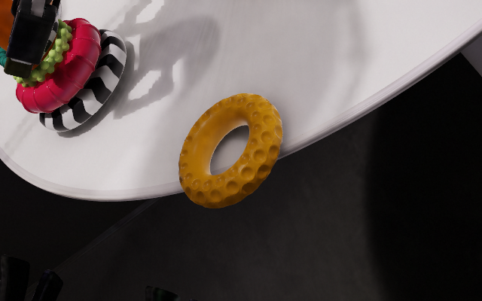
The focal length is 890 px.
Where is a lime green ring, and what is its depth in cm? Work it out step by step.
Pixel: (62, 37)
Opposite edges: (23, 86), (69, 26)
Apparent size = √((69 - 23)² + (86 - 26)²) = 76 px
Real size ≈ 6.6 cm
Depth = focal length · real size / apparent size = 890 · 6.6 / 76 = 77.3 cm
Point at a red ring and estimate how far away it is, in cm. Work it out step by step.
Pixel: (84, 65)
Opposite edges: (30, 112), (94, 25)
Apparent size = √((94 - 30)² + (112 - 25)²) = 108 px
Real size ≈ 9.5 cm
Depth = focal length · real size / apparent size = 890 · 9.5 / 108 = 78.3 cm
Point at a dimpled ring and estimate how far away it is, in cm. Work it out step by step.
Pixel: (267, 116)
Opposite edges: (189, 198), (271, 103)
Apparent size = √((271 - 189)² + (198 - 103)²) = 125 px
Real size ≈ 8.7 cm
Depth = focal length · real size / apparent size = 890 · 8.7 / 125 = 61.9 cm
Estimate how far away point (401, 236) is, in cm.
189.1
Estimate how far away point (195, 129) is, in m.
0.64
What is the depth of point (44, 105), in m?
0.76
